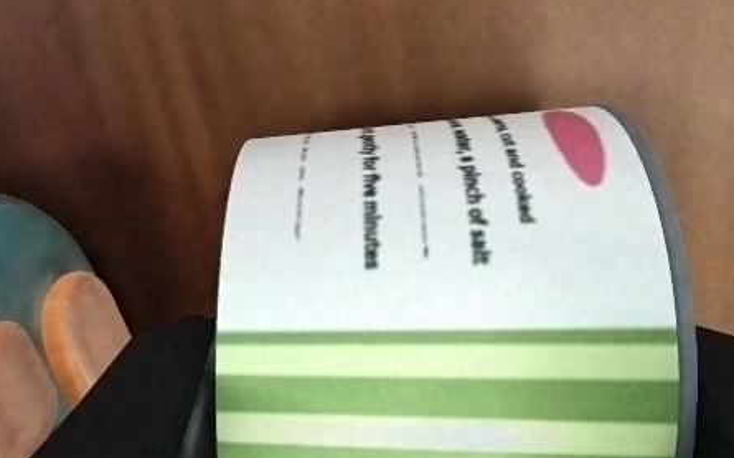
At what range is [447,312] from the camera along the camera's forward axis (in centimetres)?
8.2

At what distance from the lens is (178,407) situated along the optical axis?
0.255 feet

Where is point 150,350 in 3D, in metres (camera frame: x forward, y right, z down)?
(0.087, -0.025, 0.014)

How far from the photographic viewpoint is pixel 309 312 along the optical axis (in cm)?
8.3

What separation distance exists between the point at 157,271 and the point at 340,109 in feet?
0.158

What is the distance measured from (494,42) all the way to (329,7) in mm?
28

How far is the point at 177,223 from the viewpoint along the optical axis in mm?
140

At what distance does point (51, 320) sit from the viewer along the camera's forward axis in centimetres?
11.5

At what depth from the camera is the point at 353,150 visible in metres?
0.097

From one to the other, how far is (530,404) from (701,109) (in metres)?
0.076

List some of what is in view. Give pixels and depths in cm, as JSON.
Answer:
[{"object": "can", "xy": [406, 359], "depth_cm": 8.2}]

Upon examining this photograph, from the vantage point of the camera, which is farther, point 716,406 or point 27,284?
point 27,284

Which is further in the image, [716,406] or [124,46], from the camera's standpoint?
[124,46]

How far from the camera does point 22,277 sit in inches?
4.40

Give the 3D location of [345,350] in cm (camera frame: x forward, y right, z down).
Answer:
(8.2, -0.2, 1.3)

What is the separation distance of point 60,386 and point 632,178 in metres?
0.089

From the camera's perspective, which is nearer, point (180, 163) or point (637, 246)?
point (637, 246)

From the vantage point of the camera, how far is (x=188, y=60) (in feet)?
0.413
